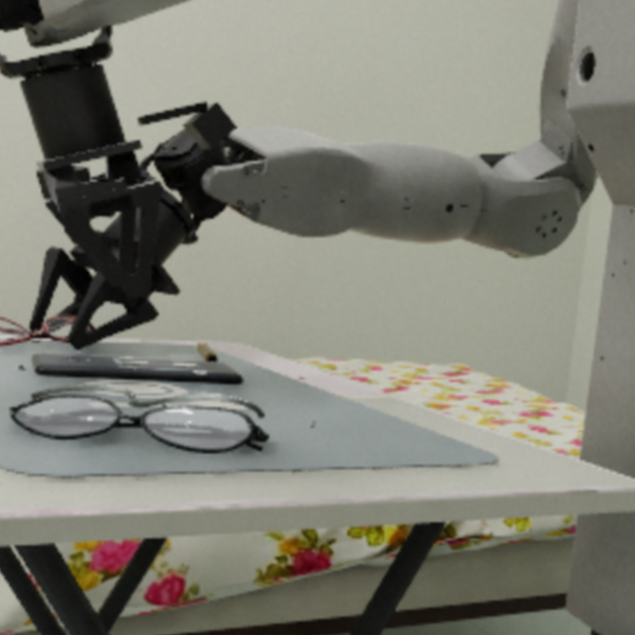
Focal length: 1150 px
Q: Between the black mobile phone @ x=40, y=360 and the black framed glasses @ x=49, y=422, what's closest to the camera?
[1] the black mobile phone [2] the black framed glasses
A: [2]
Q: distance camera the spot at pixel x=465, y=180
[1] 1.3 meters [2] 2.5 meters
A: [1]
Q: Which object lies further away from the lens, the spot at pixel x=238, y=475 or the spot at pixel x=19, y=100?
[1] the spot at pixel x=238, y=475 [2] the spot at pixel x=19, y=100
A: [2]
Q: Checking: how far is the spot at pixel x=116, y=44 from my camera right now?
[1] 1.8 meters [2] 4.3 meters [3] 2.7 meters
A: [3]
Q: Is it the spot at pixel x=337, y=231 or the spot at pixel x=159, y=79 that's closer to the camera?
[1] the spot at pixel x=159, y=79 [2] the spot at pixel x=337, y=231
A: [2]
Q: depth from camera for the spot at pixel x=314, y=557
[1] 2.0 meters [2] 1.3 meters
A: [2]
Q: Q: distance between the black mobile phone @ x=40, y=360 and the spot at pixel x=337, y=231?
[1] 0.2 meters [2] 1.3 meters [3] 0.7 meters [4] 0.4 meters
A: [4]
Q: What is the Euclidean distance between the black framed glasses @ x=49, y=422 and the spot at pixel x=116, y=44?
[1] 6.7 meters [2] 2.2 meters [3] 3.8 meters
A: [2]
